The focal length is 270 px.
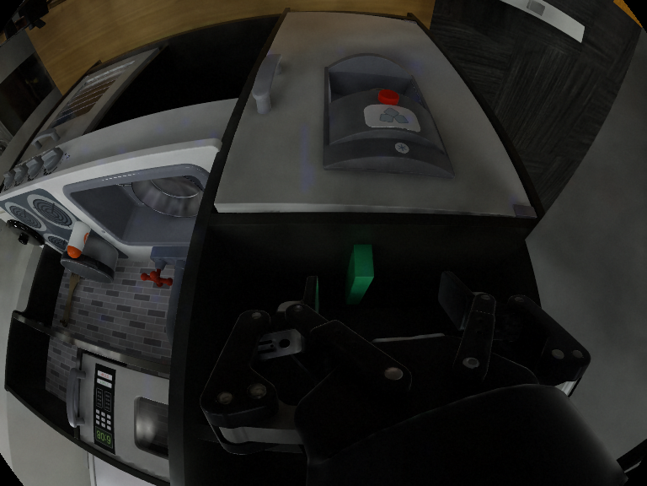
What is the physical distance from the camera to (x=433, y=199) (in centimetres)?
18.8

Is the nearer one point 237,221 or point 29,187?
point 237,221

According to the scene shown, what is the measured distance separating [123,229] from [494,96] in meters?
1.343

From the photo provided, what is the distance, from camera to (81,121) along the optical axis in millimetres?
304

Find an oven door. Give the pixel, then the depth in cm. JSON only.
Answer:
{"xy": [107, 83], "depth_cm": 37.9}

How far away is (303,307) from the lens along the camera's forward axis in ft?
0.383

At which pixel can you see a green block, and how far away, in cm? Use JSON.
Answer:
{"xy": [363, 258], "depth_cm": 20.2}

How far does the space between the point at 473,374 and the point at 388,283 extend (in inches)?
9.64

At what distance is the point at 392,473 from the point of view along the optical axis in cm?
3.0

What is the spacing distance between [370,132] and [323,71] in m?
0.149

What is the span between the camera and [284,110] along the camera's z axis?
0.230 m

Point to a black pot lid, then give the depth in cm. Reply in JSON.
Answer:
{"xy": [23, 231], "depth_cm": 31.0}

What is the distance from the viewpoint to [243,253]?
23.0cm

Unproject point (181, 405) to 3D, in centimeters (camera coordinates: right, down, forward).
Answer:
(-8.8, 10.1, 12.7)

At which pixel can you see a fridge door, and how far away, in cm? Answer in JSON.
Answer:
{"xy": [429, 139], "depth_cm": 19.1}

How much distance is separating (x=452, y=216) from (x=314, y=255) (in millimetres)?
120

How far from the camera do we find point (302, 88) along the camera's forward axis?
0.249 meters

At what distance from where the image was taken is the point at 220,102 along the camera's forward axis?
0.874 ft

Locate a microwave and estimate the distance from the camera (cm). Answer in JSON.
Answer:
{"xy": [113, 391], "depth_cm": 25.0}

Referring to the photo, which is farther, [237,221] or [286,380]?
[286,380]

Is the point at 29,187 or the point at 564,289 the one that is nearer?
the point at 564,289

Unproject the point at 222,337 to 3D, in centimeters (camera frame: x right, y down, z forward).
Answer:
(-8.5, 8.0, 20.5)

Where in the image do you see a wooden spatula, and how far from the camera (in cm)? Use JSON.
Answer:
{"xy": [73, 277], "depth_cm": 44.3}
